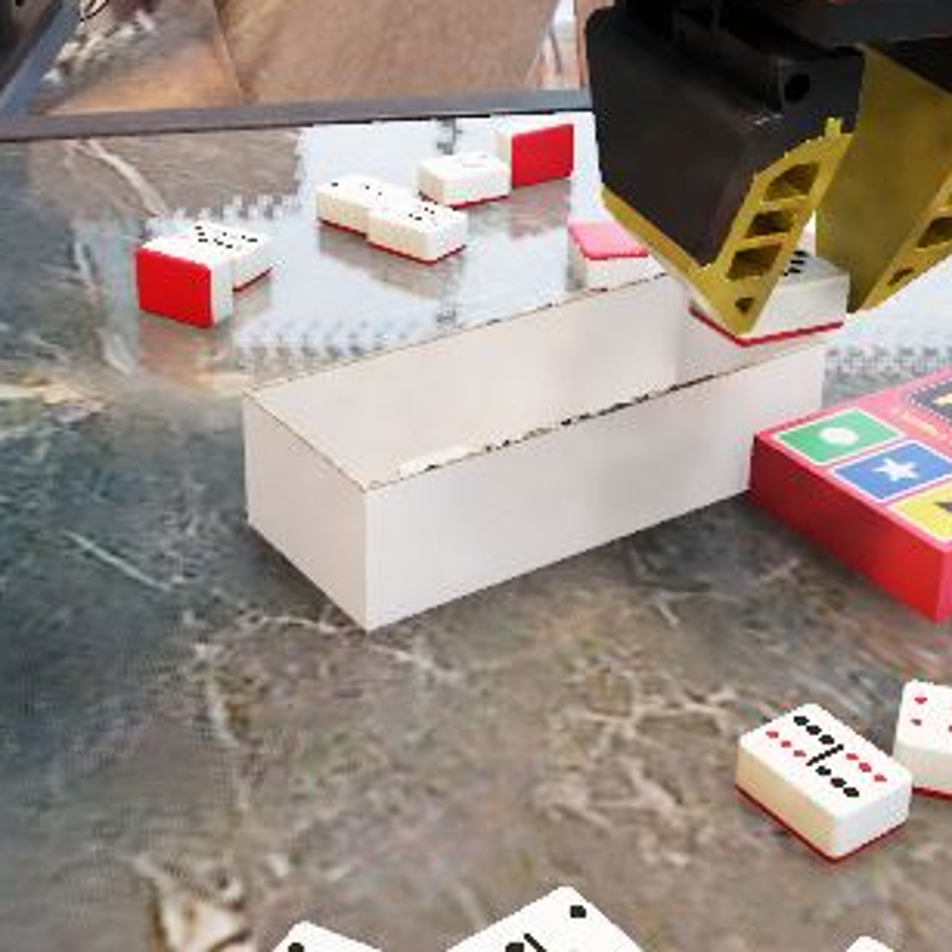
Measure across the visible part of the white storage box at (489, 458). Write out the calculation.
Physical size ≈ 15.6 cm
Opposite edges: (251, 524), (824, 366)
Apparent size = √((824 - 251)² + (524 - 366)²) = 594 px
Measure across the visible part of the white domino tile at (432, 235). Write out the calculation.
Physical size ≈ 3.6 cm
Opposite edges: (369, 214), (467, 247)
Apparent size = √((467 - 369)² + (247 - 214)²) = 103 px
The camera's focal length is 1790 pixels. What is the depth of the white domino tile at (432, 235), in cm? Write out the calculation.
Depth = focal length × physical size / apparent size = 1790 × 3.6 / 103 = 62.6 cm
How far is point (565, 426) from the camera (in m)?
0.43
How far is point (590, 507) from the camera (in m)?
0.44
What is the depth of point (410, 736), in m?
0.38
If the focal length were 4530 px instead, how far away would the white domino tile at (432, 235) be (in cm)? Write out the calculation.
Depth = focal length × physical size / apparent size = 4530 × 3.6 / 103 = 158.3 cm
